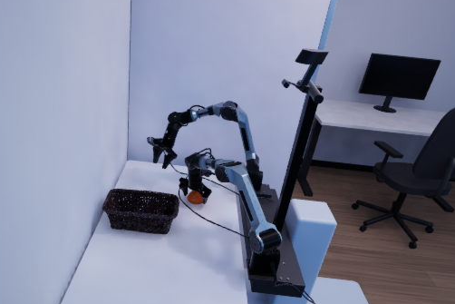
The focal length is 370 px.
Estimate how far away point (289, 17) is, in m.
1.718
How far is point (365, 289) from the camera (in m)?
2.450
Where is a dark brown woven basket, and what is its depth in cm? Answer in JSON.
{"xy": [129, 216], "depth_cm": 145.6}
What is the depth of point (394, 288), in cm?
248.9
